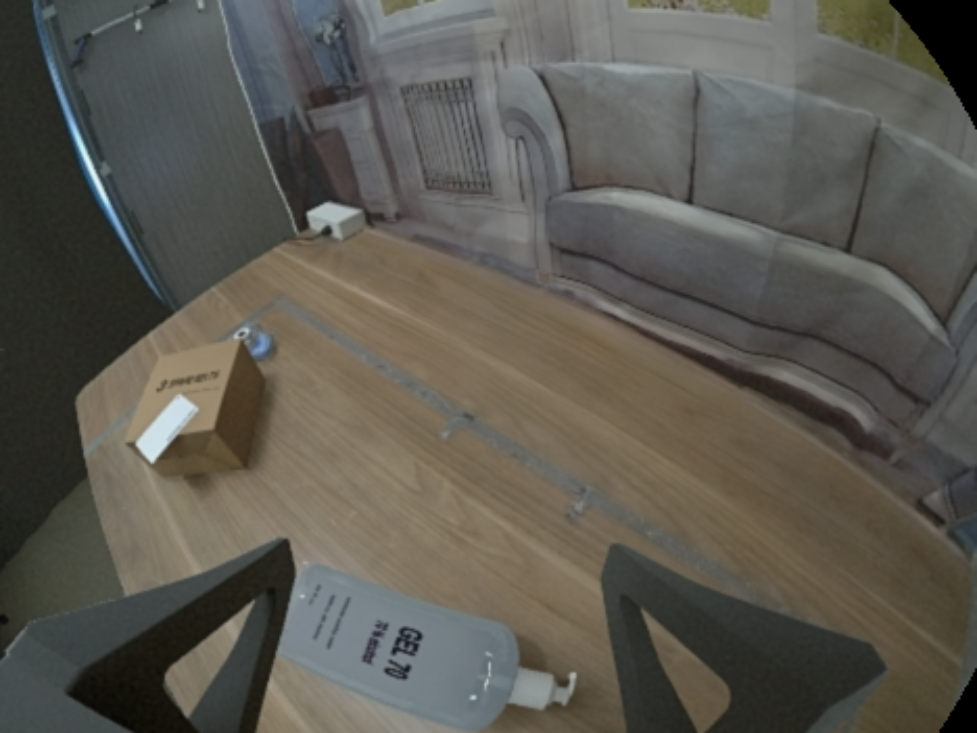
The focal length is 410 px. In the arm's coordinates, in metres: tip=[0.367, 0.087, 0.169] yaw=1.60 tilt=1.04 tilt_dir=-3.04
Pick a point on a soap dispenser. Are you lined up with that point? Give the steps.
Soap dispenser: pixel (372, 629)
Spot straight below the gripper: (476, 642)
Gap right in the image ≈ -0.078 m
Gap up in the image ≈ 0.006 m
Image right, in the arm's axes = (cos(yaw), sin(yaw)) = (cos(1.60), sin(1.60)) = (-0.029, 1.000)
Image up, in the arm's axes = (-sin(yaw), cos(yaw)) = (-1.000, -0.029)
Move = gap right * image right + gap up * image up = -0.078 * (-0.029, 1.000) + 0.006 * (-1.000, -0.029) = (-0.004, -0.078) m
New position = tip + move = (0.367, 0.087) + (-0.004, -0.078) = (0.363, 0.009) m
Length of the move = sqrt((-0.004)^2 + (-0.078)^2) = 0.078 m
Lined up (within 0.02 m)? 0.078 >= 0.02, so no
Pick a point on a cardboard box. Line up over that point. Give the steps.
Cardboard box: pixel (226, 397)
Spot straight below the gripper: (476, 642)
Gap right in the image ≈ -0.292 m
Gap up in the image ≈ 0.240 m
Image right, in the arm's axes = (cos(yaw), sin(yaw)) = (cos(1.60), sin(1.60)) = (-0.029, 1.000)
Image up, in the arm's axes = (-sin(yaw), cos(yaw)) = (-1.000, -0.029)
Move = gap right * image right + gap up * image up = -0.292 * (-0.029, 1.000) + 0.240 * (-1.000, -0.029) = (-0.232, -0.299) m
New position = tip + move = (0.367, 0.087) + (-0.232, -0.299) = (0.135, -0.212) m
Length of the move = sqrt((-0.232)^2 + (-0.299)^2) = 0.378 m
Already lined up (within 0.02 m)? 0.378 >= 0.02, so no
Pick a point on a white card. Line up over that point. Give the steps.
White card: pixel (172, 424)
Spot straight below the gripper: (476, 642)
Gap right in the image ≈ -0.352 m
Gap up in the image ≈ 0.194 m
Image right, in the arm's axes = (cos(yaw), sin(yaw)) = (cos(1.60), sin(1.60)) = (-0.029, 1.000)
Image up, in the arm's axes = (-sin(yaw), cos(yaw)) = (-1.000, -0.029)
Move = gap right * image right + gap up * image up = -0.352 * (-0.029, 1.000) + 0.194 * (-1.000, -0.029) = (-0.184, -0.358) m
New position = tip + move = (0.367, 0.087) + (-0.184, -0.358) = (0.183, -0.271) m
Length of the move = sqrt((-0.184)^2 + (-0.358)^2) = 0.403 m
Already lined up (within 0.02 m)? 0.403 >= 0.02, so no
